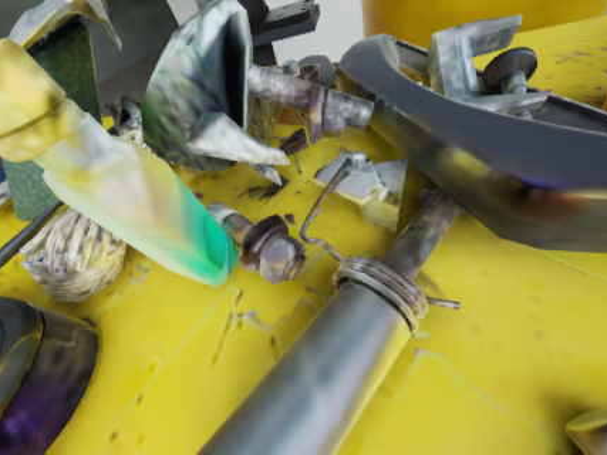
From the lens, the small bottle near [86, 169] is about 5.8 centimetres away.
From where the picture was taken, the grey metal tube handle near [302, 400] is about 5.4 centimetres away.
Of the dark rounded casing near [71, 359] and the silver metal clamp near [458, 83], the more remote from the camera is the silver metal clamp.
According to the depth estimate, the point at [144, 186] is 6.7 centimetres from the camera.
